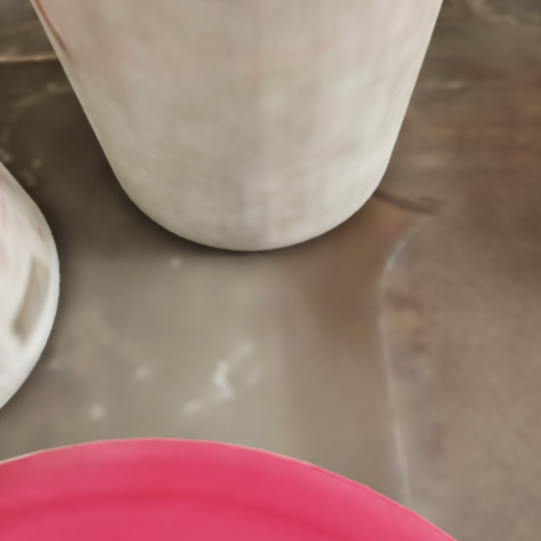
<question>Which one is deeper in the image, the point at 94,109 or the point at 336,16?</question>
<answer>The point at 94,109.</answer>
<question>is the tub at 310,119 closer than 17 cm to the camera
Yes or no?</question>
<answer>Yes.</answer>
<question>Is it the point at 212,226 or the point at 209,162 that's farther from the camera?</question>
<answer>The point at 212,226.</answer>
<question>Is the point at 123,126 in front of the point at 269,70, as seen from the camera? Yes or no?</question>
<answer>No.</answer>
<question>In this photo, does the point at 3,267 lie less than 8 cm from the point the shot was taken from? Yes or no?</question>
<answer>No.</answer>
